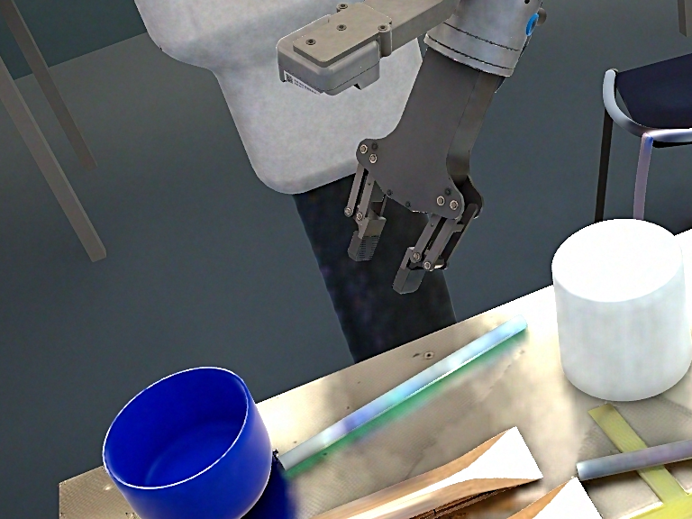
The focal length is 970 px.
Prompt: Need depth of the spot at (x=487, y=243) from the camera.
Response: About 2286 mm.

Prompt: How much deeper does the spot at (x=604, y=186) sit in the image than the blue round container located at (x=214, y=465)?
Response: About 1268 mm.

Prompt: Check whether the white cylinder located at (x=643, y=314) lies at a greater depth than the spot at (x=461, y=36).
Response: Yes.

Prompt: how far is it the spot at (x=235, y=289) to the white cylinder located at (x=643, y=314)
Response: About 1812 mm.

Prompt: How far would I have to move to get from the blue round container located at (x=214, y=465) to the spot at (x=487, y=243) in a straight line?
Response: About 1666 mm.

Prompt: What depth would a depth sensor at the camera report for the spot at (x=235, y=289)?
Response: About 2415 mm.

